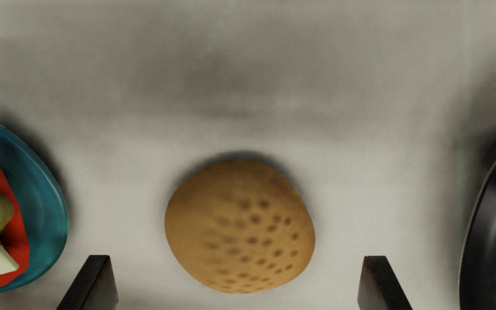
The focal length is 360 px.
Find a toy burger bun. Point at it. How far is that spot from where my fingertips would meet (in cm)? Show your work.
Where the fingertips would meet: at (238, 251), depth ≈ 13.7 cm
Toy burger bun: at (232, 223), depth ≈ 14.4 cm
Ahead = object depth - fingertip depth = 14.4 - 13.7 = 0.7 cm
Right of the fingertips ≈ -0.3 cm
Down from the fingertips ≈ -0.9 cm
Distance = √(ahead² + right² + down²) = √(0.7² + (-0.3)² + (-0.9)²) = 1.2 cm
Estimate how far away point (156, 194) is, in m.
0.163
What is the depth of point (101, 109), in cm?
14.7
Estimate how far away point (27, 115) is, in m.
0.148
